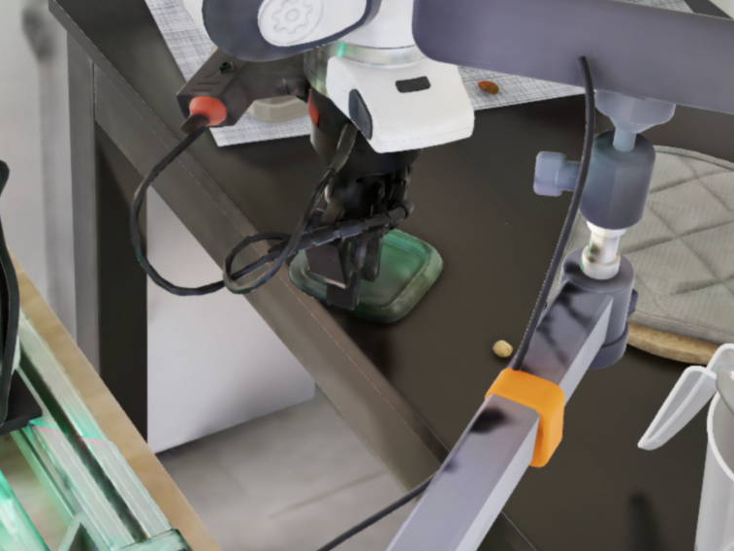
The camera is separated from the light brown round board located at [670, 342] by 1.38 m.
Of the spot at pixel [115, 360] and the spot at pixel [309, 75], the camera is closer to the spot at pixel [309, 75].
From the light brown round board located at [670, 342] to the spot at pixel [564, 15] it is 0.69 m.
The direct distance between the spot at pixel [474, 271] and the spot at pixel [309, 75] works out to 0.25 m.
